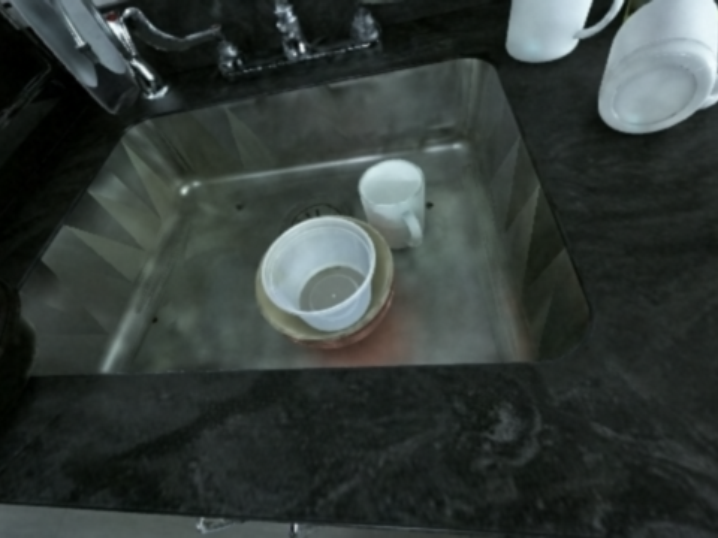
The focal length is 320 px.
What's the depth to the chrome tap located at (144, 29), in m?
=> 0.42 m.
Measured from the camera, is the small faucet located at (153, 82) farther than the spot at pixel (670, 26)? Yes or no?
=> Yes.
In terms of distance to the camera, which is greater: the spot at pixel (699, 269) or the white upright mug located at (551, 29)?
=> The white upright mug located at (551, 29).
whats closer to the camera the translucent plastic tub located at (295, 274) or the spot at pixel (685, 486)
=> The spot at pixel (685, 486).
